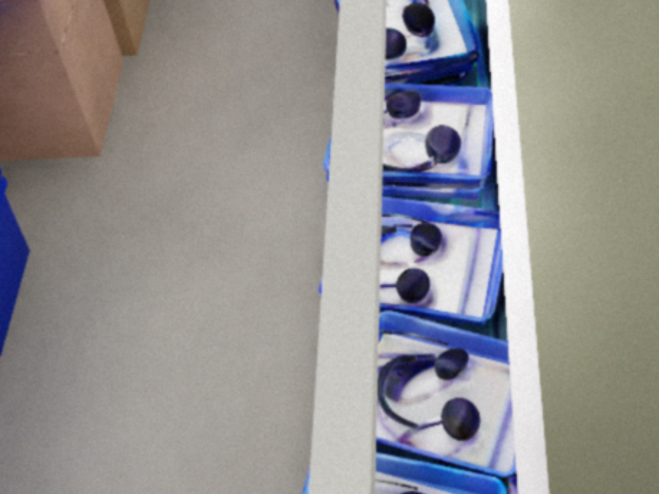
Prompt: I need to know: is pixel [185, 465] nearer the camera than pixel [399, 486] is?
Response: No.

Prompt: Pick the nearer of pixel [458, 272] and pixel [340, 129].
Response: pixel [340, 129]

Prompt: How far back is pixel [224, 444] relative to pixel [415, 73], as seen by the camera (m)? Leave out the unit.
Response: 0.49

